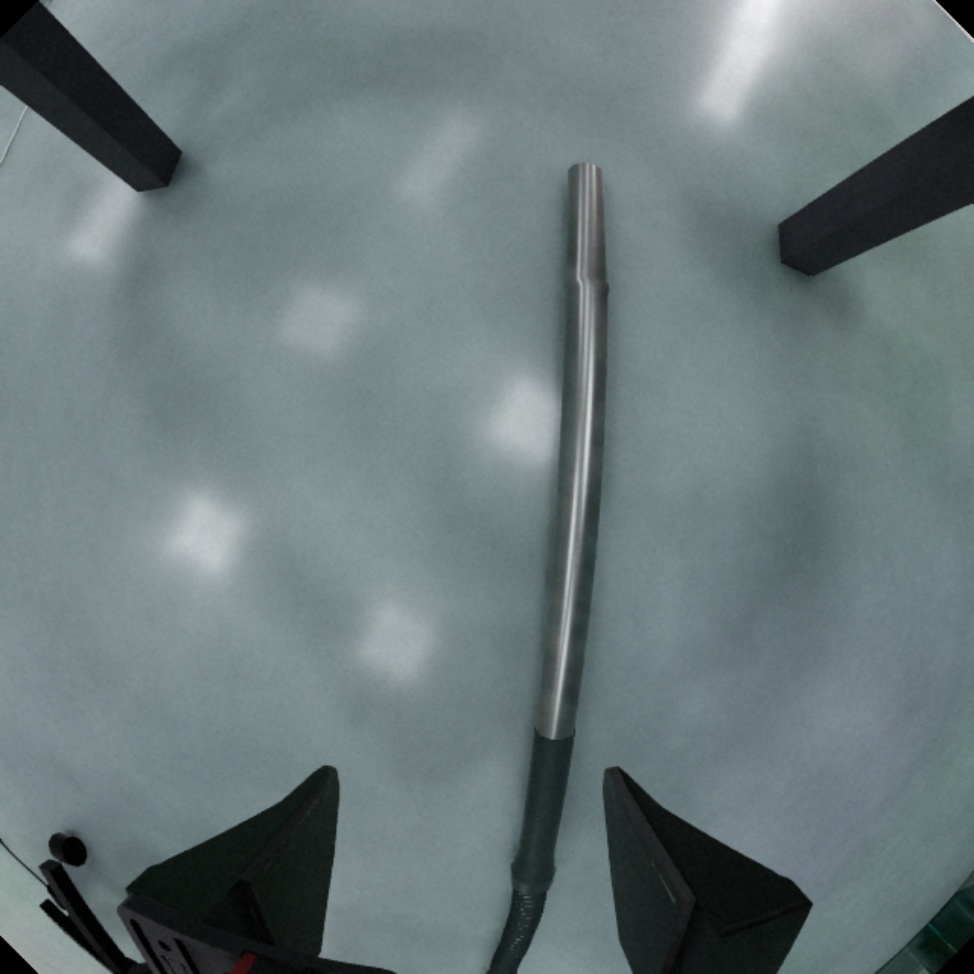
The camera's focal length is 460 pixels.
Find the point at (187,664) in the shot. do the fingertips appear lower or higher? lower
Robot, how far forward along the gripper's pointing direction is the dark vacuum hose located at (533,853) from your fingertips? approximately 8.3 inches
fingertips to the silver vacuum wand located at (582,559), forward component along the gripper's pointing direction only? approximately 6.8 inches
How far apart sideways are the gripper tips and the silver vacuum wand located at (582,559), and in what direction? right 2.7 inches
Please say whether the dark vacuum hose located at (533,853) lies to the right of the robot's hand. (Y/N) Y
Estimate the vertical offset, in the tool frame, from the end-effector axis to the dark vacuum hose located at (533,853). down 8.2 inches
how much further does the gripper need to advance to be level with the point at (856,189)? approximately 2.3 inches
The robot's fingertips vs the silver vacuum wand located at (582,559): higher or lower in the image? lower
